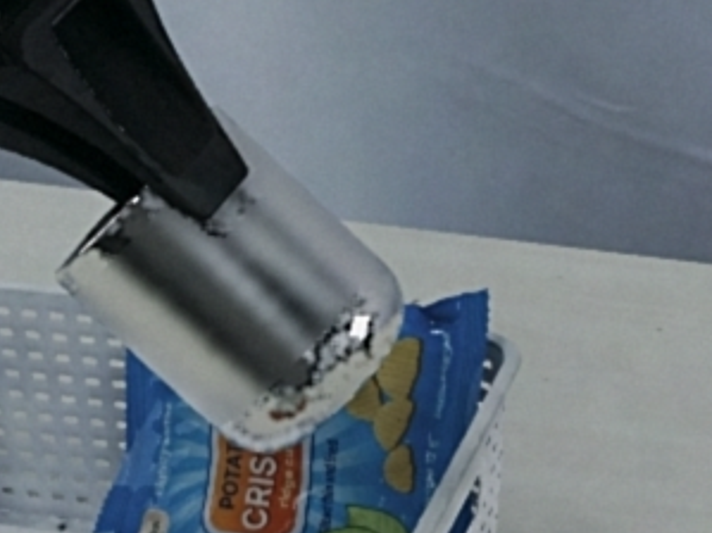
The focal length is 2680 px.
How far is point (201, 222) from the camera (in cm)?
71.8
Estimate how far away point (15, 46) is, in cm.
68.0
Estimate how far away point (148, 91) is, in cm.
71.3
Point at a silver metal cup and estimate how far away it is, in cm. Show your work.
Position in the image: (291, 317)
Edges: (136, 192), (353, 397)
Size in pixels = √((353 − 136)² + (397 − 192)²) = 299 px
Actual size ≈ 8.1 cm
Distance from the camera = focal length × actual size ÷ size in pixels = 2680 × 8.1 ÷ 299 = 72.6 cm
